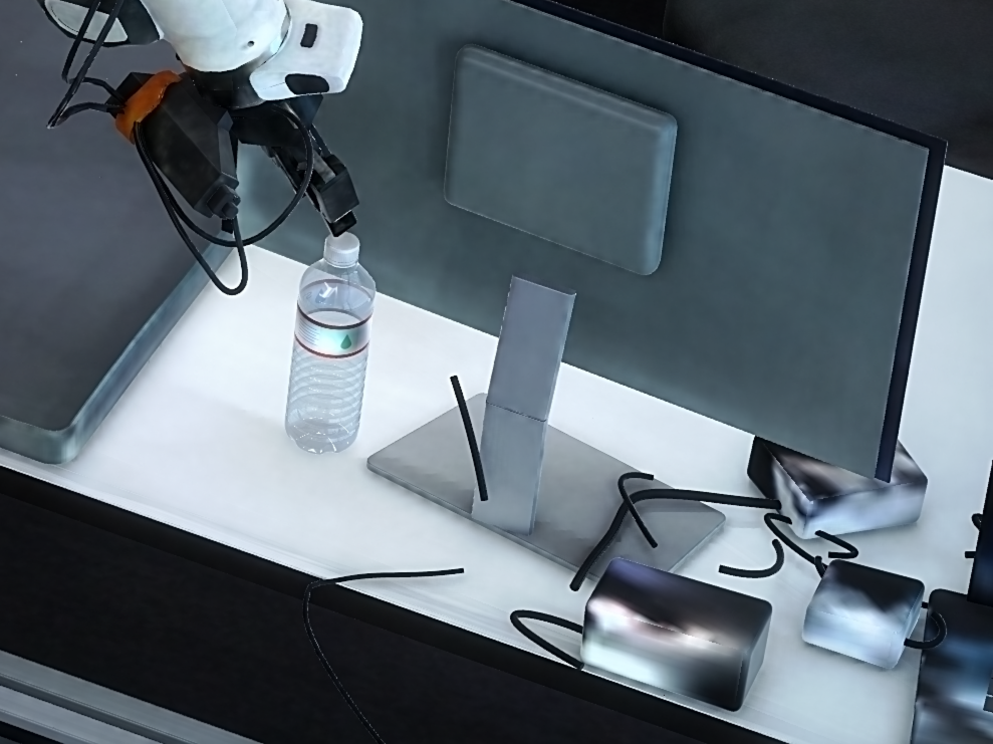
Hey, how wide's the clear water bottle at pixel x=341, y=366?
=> 6 cm.
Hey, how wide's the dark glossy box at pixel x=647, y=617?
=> 9 cm.
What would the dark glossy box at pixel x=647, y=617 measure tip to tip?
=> 14 cm.
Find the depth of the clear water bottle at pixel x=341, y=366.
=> 391 cm.
